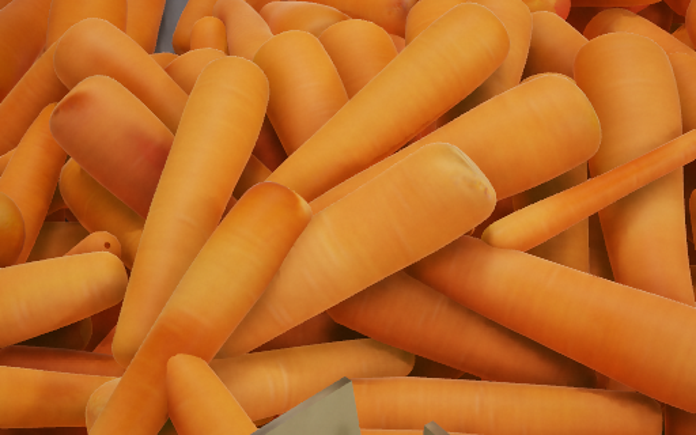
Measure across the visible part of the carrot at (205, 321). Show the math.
Real span ≈ 3.1 cm
Endpoints: (170, 298), (228, 337)
Apparent span = sqrt((228 - 170)^2 + (337 - 298)^2) = 70 px
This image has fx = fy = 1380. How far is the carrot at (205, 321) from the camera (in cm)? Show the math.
Distance from the camera = focal length * real span / apparent span = 1380 * 3.1 / 70 = 61.1 cm
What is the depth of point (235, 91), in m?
0.708
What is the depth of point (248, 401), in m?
0.631
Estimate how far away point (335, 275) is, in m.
0.627
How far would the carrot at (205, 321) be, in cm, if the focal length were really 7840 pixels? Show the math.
Distance from the camera = focal length * real span / apparent span = 7840 * 3.1 / 70 = 347.2 cm
